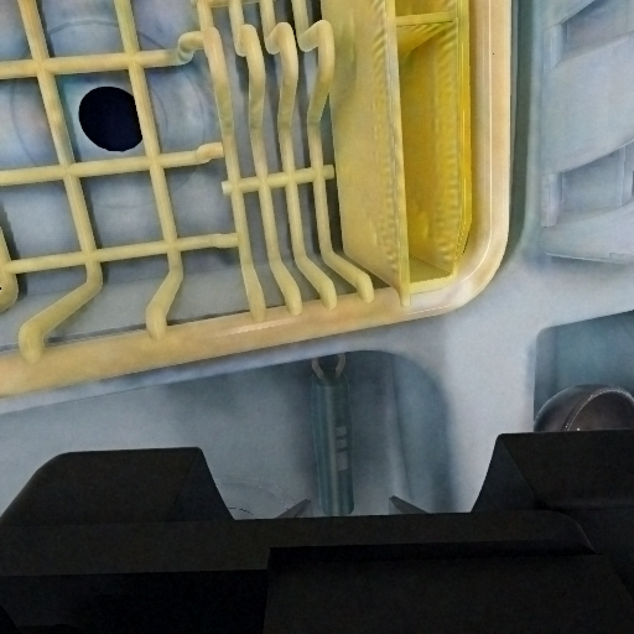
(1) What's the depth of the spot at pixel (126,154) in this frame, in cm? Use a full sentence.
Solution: The z-distance from the camera to the spot at pixel (126,154) is 13.8cm.
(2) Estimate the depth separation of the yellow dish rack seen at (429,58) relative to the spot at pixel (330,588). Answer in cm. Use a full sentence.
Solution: Taking the spot at pixel (330,588) as the reference, the yellow dish rack seen at (429,58) is farther away by 6.3cm.
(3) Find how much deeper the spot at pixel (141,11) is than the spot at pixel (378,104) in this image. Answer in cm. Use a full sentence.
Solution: The depth of the spot at pixel (141,11) exceeds that of the spot at pixel (378,104) by 3.3cm.
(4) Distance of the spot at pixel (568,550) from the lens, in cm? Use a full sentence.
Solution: The spot at pixel (568,550) sits 3.8cm from the camera.
